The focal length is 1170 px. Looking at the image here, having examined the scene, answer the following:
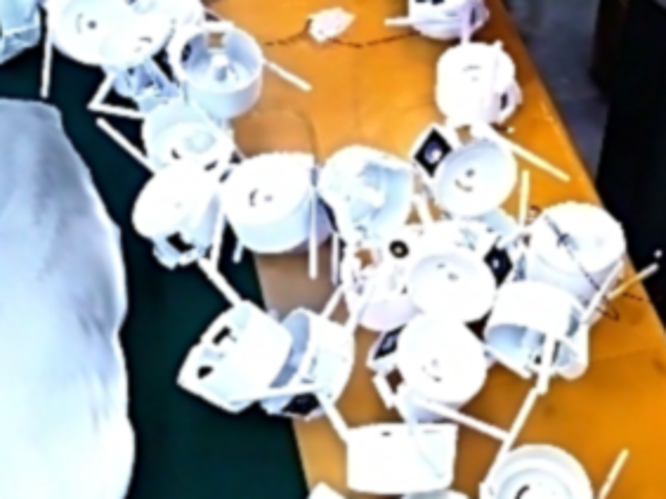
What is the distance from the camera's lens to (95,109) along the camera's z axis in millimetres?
1443

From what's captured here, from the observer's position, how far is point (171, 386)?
1.230m

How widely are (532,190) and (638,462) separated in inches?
14.76

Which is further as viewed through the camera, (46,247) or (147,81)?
(147,81)

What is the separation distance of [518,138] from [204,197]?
0.420 metres

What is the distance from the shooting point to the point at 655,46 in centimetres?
163.8

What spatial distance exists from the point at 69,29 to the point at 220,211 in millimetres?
372

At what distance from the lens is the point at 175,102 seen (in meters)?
1.418

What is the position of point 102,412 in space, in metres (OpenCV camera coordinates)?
(-0.212, 0.151, 1.113)

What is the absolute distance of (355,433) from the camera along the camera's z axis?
3.521ft

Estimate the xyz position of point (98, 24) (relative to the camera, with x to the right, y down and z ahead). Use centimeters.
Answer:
(-28.9, -27.9, 148.8)

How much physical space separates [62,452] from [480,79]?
2.283 feet

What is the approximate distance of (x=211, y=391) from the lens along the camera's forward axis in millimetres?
1125

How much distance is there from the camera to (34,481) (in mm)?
1044

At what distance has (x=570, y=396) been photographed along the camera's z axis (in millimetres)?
1192

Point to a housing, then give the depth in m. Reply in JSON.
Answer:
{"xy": [201, 88], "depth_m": 1.334}
